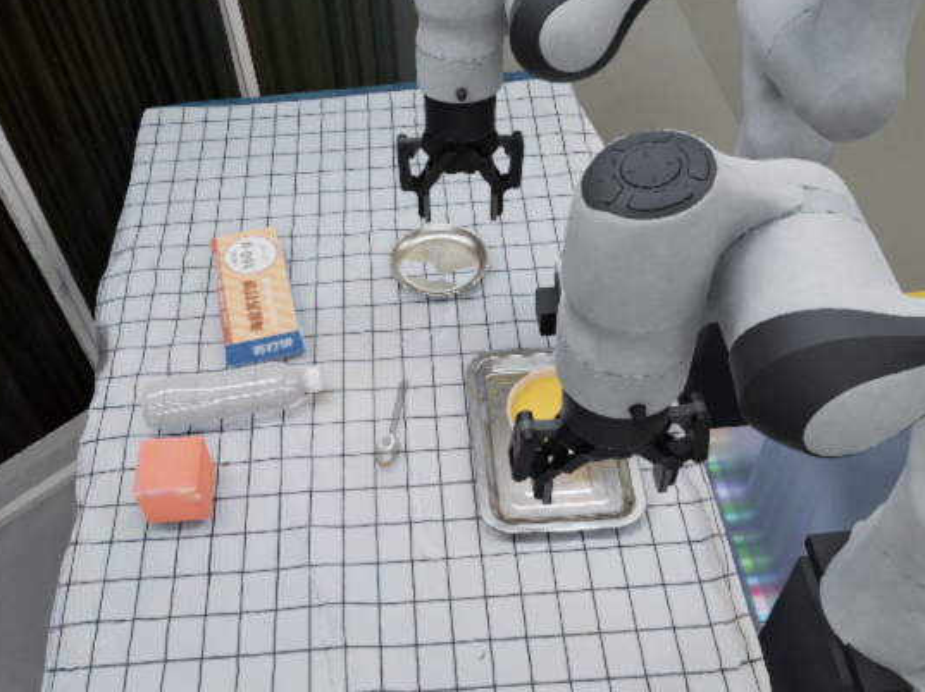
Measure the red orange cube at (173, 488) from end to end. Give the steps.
Real span ≈ 9.6 cm
Endpoints: (170, 437), (176, 521)
Apparent span = √((176 − 170)² + (521 − 437)²) = 84 px
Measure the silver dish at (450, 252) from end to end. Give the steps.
Real span ≈ 13.9 cm
Endpoints: (389, 259), (489, 259)
Apparent span = 489 − 389 = 100 px
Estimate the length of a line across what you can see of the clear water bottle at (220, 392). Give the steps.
Real span ≈ 19.5 cm
Endpoints: (141, 406), (304, 379)
Apparent span = √((304 − 141)² + (406 − 379)²) = 165 px
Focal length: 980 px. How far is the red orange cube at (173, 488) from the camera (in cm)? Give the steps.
Distance from the camera = focal length × real span / apparent span = 980 × 9.6 / 84 = 112.0 cm
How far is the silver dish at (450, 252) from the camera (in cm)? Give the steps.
Distance from the camera = focal length × real span / apparent span = 980 × 13.9 / 100 = 136.2 cm
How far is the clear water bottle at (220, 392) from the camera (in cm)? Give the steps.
Distance from the camera = focal length × real span / apparent span = 980 × 19.5 / 165 = 115.8 cm
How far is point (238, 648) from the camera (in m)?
1.021
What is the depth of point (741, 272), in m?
0.540
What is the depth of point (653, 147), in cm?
54.0
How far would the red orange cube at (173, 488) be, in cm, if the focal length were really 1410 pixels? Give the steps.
Distance from the camera = focal length × real span / apparent span = 1410 × 9.6 / 84 = 161.1 cm
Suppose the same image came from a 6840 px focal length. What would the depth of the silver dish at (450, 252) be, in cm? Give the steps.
Distance from the camera = focal length × real span / apparent span = 6840 × 13.9 / 100 = 950.8 cm
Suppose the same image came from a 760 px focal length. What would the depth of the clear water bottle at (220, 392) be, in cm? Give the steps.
Distance from the camera = focal length × real span / apparent span = 760 × 19.5 / 165 = 89.8 cm
